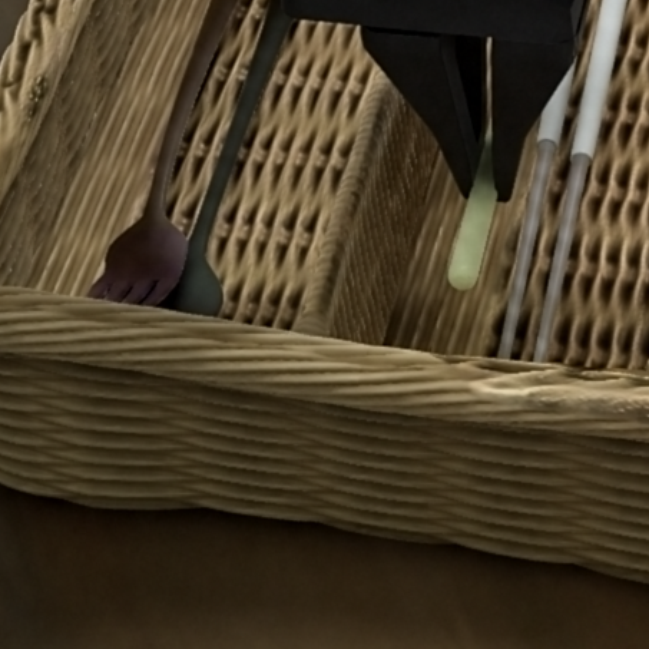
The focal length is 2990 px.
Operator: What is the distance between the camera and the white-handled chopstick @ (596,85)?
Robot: 86.4 centimetres.
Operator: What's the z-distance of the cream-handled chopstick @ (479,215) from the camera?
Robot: 75.7 centimetres.
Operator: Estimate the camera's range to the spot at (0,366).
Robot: 74.4 centimetres.
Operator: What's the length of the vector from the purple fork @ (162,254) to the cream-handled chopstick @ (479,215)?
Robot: 10.8 centimetres.
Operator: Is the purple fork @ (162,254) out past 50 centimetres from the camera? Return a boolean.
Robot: True
